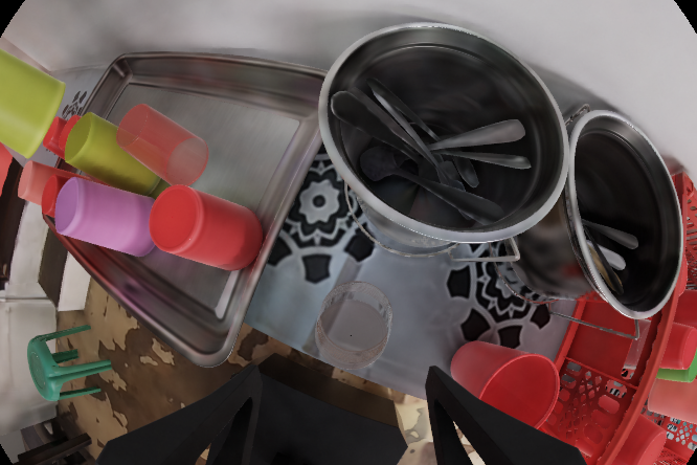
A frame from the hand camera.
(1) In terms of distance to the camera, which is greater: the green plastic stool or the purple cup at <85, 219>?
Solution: The green plastic stool.
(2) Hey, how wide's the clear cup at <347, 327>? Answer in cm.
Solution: Roughly 5.3 cm.
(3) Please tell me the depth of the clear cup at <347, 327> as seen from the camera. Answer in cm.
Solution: Roughly 18.1 cm.
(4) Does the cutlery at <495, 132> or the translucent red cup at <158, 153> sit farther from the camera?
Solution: The translucent red cup.
